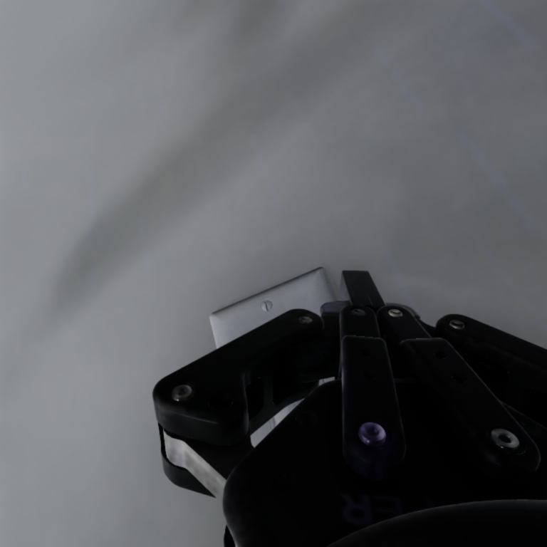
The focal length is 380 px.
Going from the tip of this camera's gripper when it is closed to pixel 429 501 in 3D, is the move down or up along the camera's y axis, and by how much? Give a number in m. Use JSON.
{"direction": "down", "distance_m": 0.034}

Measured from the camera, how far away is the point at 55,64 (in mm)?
404

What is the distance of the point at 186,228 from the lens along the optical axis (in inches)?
10.52

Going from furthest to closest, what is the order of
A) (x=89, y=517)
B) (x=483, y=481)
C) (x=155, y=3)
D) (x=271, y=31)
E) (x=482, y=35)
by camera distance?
(x=155, y=3), (x=271, y=31), (x=482, y=35), (x=89, y=517), (x=483, y=481)

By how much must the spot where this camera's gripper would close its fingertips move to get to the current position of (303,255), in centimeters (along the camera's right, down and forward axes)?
(-1.8, -1.9, 5.5)

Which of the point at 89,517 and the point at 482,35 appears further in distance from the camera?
the point at 482,35

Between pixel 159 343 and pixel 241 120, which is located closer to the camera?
pixel 159 343

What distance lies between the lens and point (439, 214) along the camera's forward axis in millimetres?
210

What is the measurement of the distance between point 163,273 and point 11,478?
0.534 feet

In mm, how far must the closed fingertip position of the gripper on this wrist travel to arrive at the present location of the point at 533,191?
113

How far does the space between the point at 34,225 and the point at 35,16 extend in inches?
12.23

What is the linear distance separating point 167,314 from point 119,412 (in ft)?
0.21

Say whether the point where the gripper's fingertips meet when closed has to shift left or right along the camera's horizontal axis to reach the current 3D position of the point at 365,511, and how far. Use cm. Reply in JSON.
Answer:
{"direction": "left", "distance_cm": 2.0}

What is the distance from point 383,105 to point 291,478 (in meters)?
0.24

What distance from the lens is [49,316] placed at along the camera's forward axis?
0.28m

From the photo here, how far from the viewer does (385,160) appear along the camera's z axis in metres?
0.23

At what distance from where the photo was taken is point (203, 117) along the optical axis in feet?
0.98

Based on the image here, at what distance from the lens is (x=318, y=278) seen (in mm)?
216

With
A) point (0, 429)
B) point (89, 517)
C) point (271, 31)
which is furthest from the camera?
point (271, 31)

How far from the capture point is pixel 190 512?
20.1cm

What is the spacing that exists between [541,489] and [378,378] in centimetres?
3.5

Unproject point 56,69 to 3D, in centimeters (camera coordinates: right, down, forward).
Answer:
(-22.7, -21.4, 40.0)

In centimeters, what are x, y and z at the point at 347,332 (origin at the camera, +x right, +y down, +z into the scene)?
(2.2, 1.8, 11.5)

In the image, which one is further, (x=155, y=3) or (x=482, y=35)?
(x=155, y=3)

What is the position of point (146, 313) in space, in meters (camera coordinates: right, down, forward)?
(-0.085, 0.027, 0.254)

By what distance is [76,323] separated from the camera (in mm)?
272
